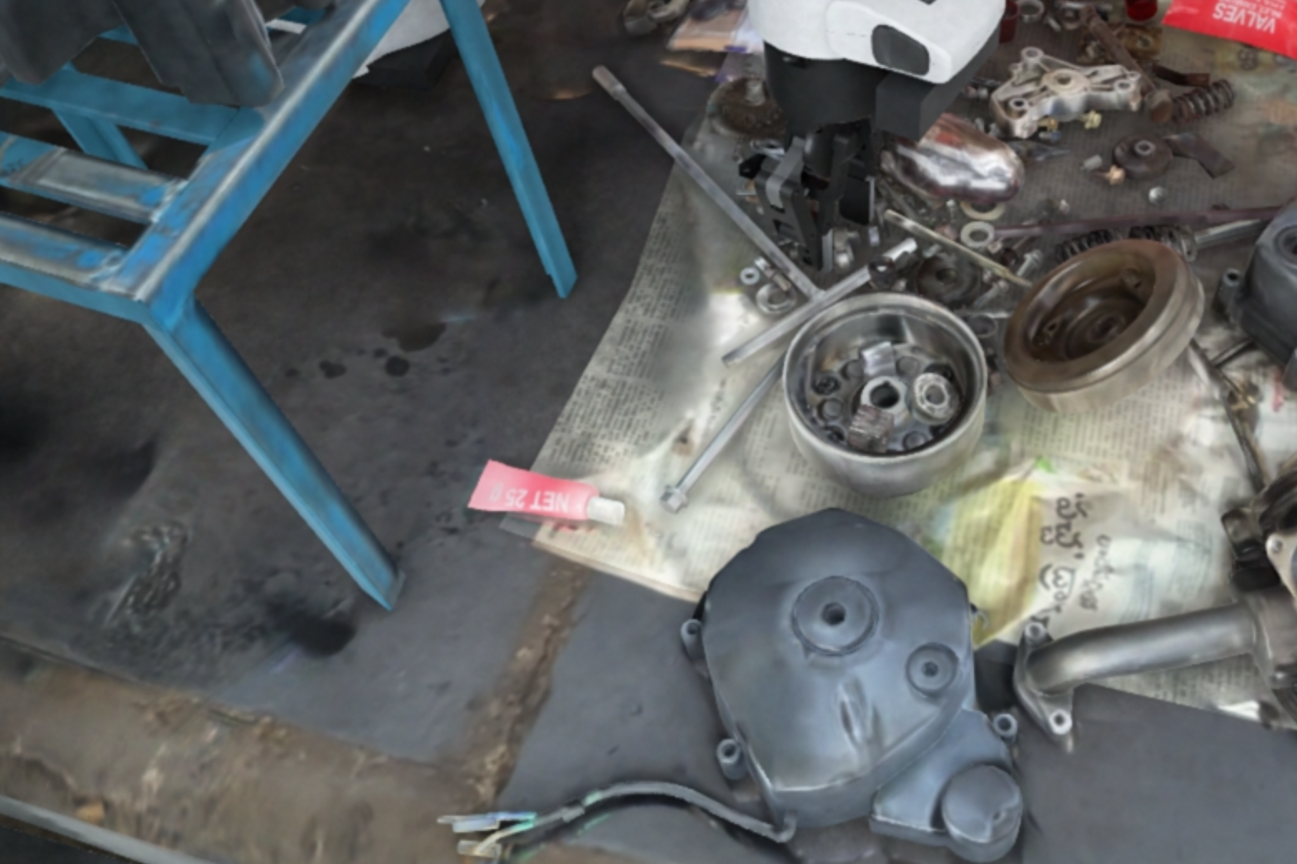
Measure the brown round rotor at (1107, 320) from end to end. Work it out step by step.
Actual size ≈ 11.2 cm
Endpoints: (1013, 383), (1190, 266)
Size in pixels = sqrt((1190 - 1013)^2 + (383 - 266)^2) = 212 px
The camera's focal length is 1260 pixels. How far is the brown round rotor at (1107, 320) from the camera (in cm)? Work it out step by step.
Distance from the camera = focal length * actual size / size in pixels = 1260 * 11.2 / 212 = 66.6 cm
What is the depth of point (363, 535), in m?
0.647
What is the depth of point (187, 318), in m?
0.485
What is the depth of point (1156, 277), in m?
0.673
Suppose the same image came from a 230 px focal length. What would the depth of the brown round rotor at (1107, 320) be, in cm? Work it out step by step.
Distance from the camera = focal length * actual size / size in pixels = 230 * 11.2 / 212 = 12.2 cm
